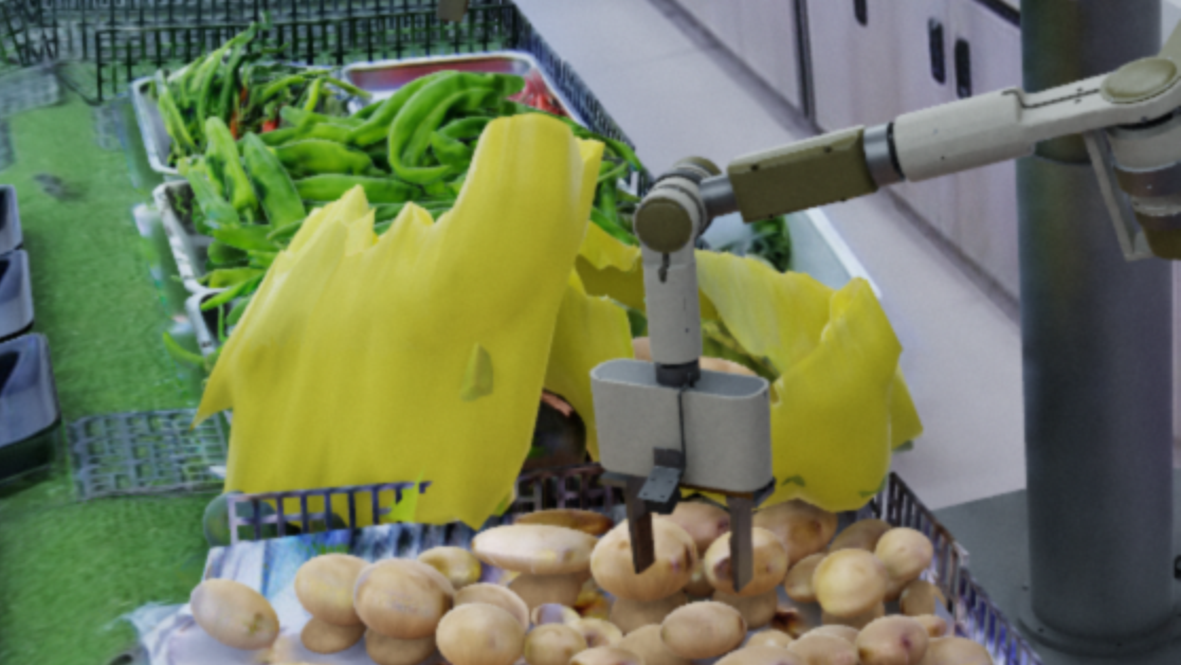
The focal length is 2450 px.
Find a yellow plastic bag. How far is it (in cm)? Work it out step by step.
Position in the image: (500, 229)
Edges: (267, 273), (550, 346)
Size in the image = √((550 − 267)² + (346 − 273)²) = 292 px
True size ≈ 28.0 cm
Distance from the camera = focal length × true size ÷ size in the image = 2450 × 28.0 ÷ 292 = 234.9 cm
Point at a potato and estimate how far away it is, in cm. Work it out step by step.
Position in the image: (705, 623)
Edges: (660, 630), (744, 630)
Size in the image = 744 − 660 = 84 px
True size ≈ 7.4 cm
Distance from the camera = focal length × true size ÷ size in the image = 2450 × 7.4 ÷ 84 = 215.8 cm
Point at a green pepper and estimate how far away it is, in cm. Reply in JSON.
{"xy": [411, 113], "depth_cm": 291.4}
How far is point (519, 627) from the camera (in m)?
2.07
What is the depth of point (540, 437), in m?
2.32
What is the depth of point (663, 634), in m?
2.03
